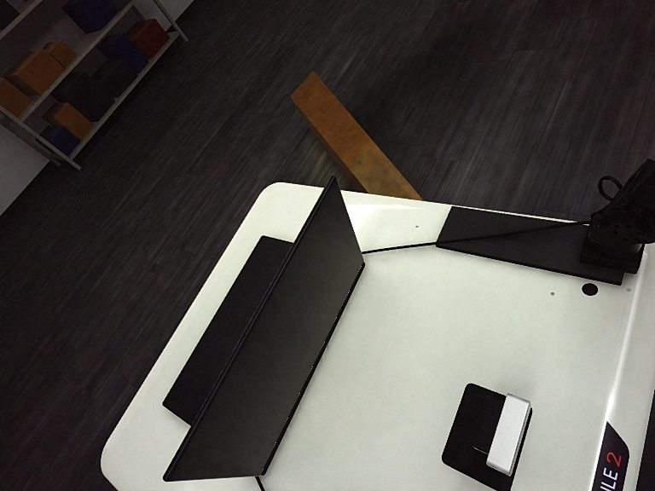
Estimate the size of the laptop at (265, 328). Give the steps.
Physical size ≈ 37.9 cm
Edges: (194, 479), (337, 180)
Size in the image = √((337 − 194)² + (479 − 180)²) = 331 px
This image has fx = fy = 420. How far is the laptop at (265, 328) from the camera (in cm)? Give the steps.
Depth = focal length × physical size ÷ size in the image = 420 × 37.9 ÷ 331 = 48.1 cm
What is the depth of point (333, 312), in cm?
68.0
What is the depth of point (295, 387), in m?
0.630
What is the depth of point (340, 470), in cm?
58.7
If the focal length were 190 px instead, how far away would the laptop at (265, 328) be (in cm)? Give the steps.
Depth = focal length × physical size ÷ size in the image = 190 × 37.9 ÷ 331 = 21.8 cm
